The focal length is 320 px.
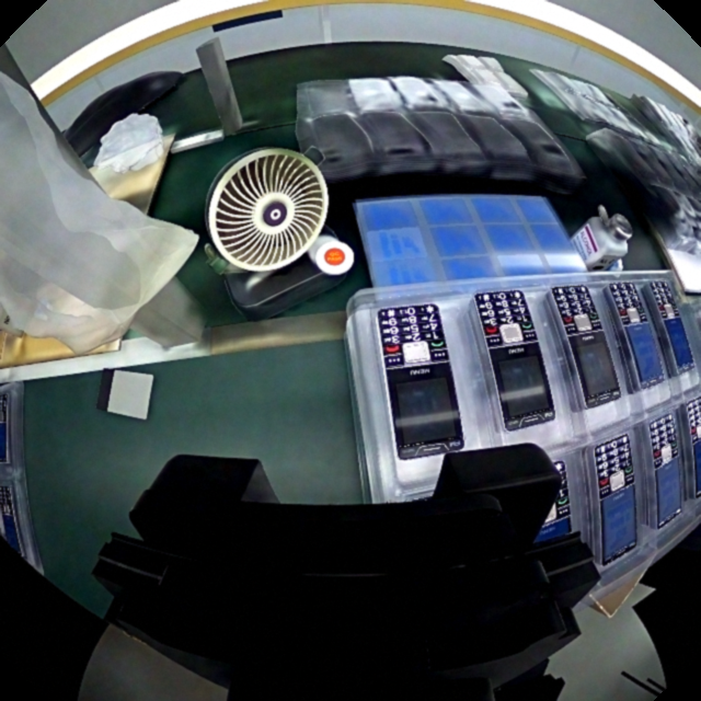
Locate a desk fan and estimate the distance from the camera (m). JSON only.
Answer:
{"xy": [264, 282], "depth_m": 0.322}

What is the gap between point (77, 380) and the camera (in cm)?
33.0

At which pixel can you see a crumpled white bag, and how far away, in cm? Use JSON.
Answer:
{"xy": [129, 151], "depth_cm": 36.9}

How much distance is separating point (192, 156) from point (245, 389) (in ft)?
1.482

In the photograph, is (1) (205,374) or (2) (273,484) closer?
(2) (273,484)

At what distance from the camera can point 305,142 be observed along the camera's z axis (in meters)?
0.401

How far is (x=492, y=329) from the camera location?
0.790 ft

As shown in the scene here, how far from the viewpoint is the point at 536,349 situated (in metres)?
0.234

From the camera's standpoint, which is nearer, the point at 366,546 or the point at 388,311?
the point at 366,546

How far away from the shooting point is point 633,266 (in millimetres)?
371

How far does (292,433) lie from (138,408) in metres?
0.194

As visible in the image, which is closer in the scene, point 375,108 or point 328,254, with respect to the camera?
point 328,254

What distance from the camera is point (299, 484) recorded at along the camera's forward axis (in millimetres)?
294

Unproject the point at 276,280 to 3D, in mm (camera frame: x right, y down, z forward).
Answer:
(-77, -73, 322)

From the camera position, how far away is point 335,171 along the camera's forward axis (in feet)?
1.231

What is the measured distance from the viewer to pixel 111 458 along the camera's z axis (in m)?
0.300

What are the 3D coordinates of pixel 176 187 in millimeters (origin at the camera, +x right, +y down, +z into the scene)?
(-289, -271, 430)

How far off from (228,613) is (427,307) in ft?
0.792

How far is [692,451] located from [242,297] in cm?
53.8
